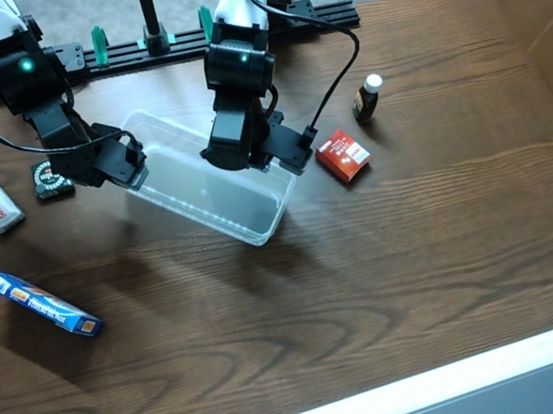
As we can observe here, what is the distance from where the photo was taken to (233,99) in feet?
1.902

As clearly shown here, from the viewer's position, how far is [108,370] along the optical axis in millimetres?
737

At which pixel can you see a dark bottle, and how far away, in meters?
(366,100), 0.878 meters

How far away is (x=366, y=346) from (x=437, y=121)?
1.628 feet

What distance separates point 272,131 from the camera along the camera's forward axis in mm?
692

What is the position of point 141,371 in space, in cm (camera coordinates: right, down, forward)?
(-22.5, 27.4, 73.9)

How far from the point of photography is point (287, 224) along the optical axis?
852mm

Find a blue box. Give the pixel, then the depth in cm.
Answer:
(44,300), 67.3 cm

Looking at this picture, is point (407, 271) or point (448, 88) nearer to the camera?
point (407, 271)

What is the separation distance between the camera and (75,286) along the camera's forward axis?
2.575 feet

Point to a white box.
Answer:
[4, 215]

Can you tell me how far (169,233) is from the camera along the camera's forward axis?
831 millimetres

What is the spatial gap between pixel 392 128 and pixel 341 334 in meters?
0.440

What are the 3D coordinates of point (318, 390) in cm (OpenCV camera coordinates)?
(7.0, 30.7, 74.5)

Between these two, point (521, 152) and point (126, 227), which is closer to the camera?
point (126, 227)

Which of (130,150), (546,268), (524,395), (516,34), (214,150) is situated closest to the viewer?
(524,395)

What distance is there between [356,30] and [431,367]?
737 mm

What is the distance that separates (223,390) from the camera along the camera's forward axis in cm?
73.6

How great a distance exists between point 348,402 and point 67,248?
55.1 centimetres

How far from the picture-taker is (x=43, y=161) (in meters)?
0.870
